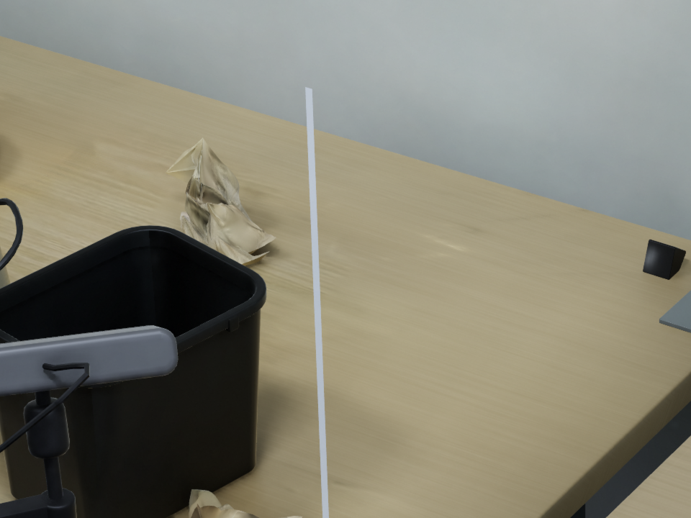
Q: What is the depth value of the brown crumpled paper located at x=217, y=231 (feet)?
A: Around 9.7 feet.
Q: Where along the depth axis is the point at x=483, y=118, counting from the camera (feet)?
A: Around 10.3 feet.
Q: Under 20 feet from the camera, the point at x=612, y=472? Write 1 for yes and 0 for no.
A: 1
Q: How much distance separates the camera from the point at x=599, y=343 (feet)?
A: Around 9.4 feet.
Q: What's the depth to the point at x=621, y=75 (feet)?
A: Around 9.9 feet.
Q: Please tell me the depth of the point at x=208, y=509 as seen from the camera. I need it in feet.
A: Around 8.5 feet.
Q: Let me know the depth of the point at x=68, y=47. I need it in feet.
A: Around 11.1 feet.
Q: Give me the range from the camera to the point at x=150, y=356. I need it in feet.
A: Around 7.6 feet.
